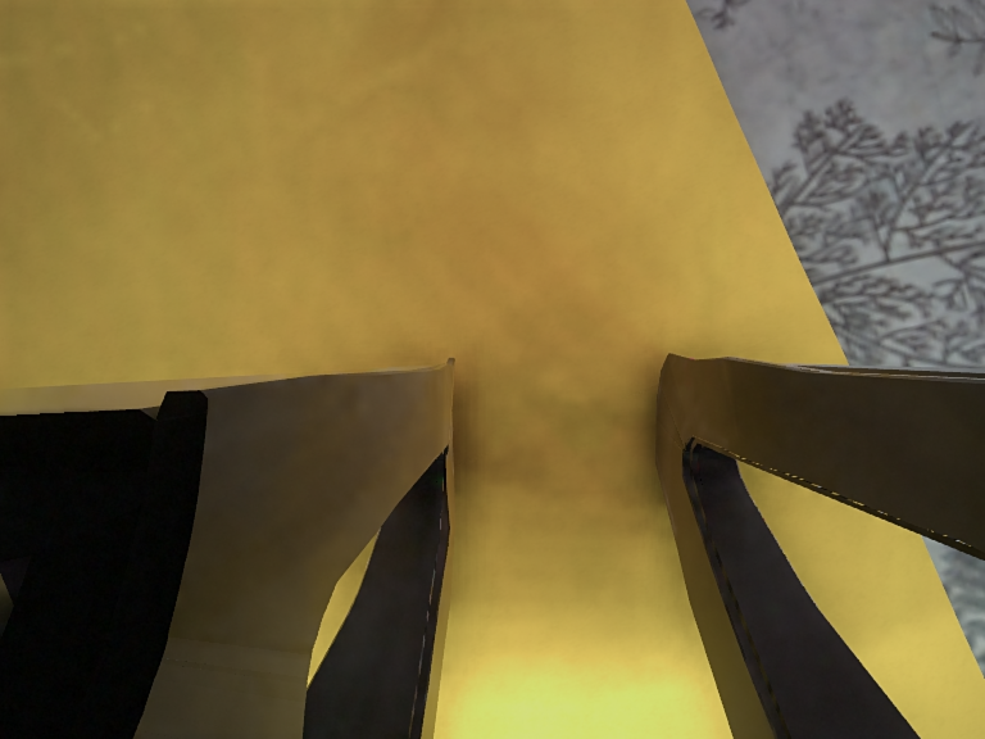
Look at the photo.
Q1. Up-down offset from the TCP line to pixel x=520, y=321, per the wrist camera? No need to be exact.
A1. Up: 1 centimeter.

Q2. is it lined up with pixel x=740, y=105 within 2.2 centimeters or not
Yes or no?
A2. No.

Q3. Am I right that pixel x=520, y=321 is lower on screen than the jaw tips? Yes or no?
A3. No.

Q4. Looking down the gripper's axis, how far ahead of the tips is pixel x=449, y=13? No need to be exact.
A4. 3 centimeters.

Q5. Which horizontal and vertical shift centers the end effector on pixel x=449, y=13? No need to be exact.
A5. Left: 2 centimeters; up: 5 centimeters.

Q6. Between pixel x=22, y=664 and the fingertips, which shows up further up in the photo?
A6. In the photo, the fingertips appear further up.

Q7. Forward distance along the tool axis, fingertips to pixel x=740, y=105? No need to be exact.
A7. 2 centimeters.

